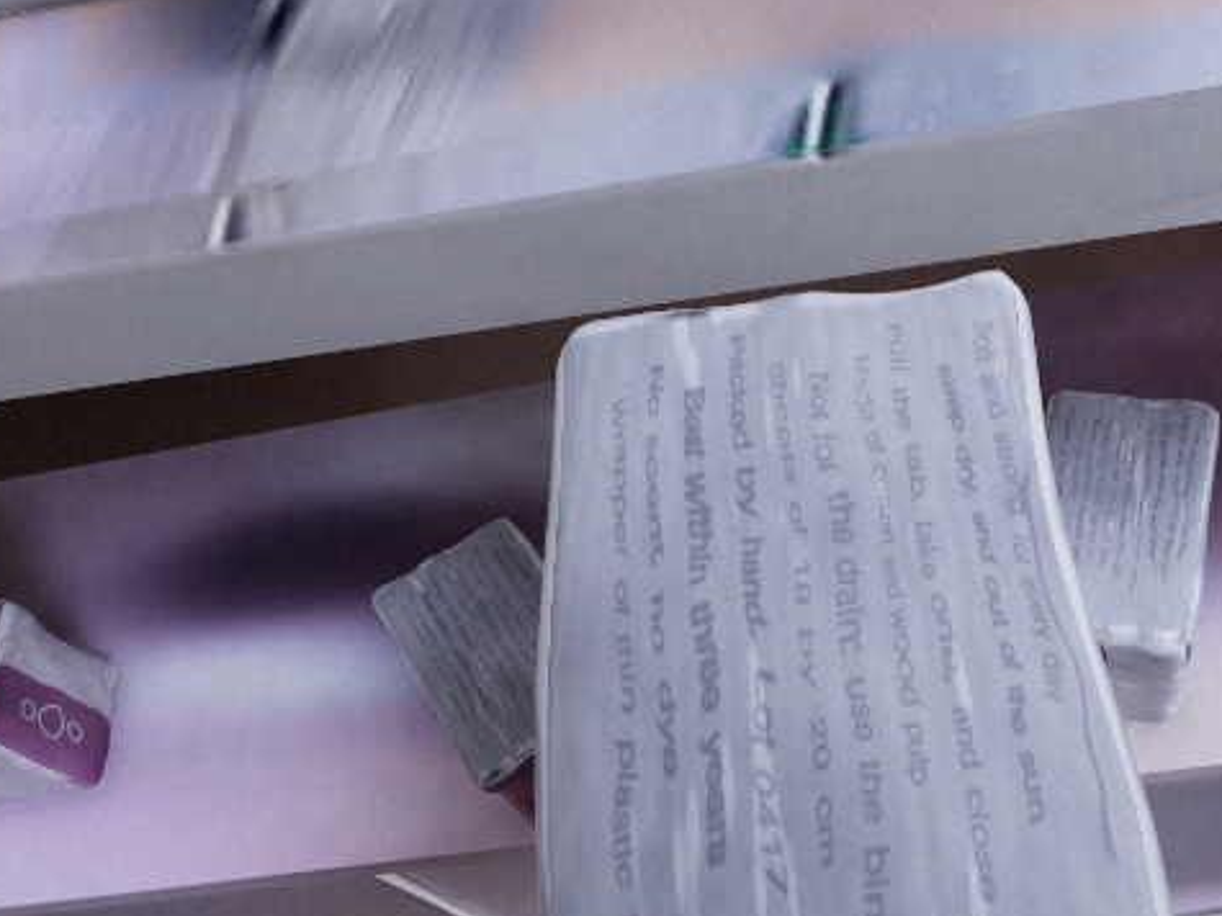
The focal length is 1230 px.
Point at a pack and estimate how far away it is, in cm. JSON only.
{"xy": [755, 827], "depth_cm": 11.8}
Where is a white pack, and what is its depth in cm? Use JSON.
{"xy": [45, 721], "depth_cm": 51.0}
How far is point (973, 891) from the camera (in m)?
0.11
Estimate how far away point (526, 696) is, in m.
0.43
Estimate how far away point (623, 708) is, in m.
0.12
